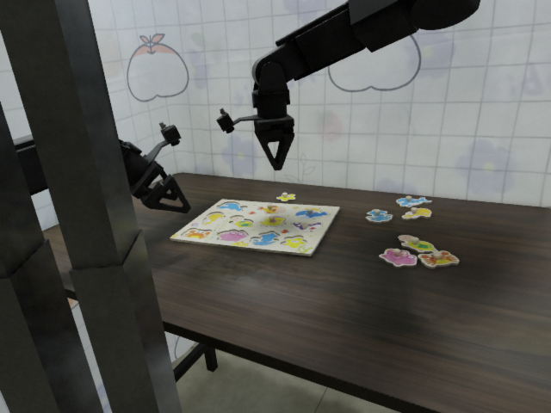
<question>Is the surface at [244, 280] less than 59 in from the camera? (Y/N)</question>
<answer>Y</answer>
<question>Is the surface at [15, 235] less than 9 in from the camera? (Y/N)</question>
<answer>N</answer>
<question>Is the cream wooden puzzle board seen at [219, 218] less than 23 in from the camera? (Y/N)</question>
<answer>N</answer>
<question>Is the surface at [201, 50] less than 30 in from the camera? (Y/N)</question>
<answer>N</answer>
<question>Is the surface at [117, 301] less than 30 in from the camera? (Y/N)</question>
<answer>Y</answer>
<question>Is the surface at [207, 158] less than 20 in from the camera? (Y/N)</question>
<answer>N</answer>
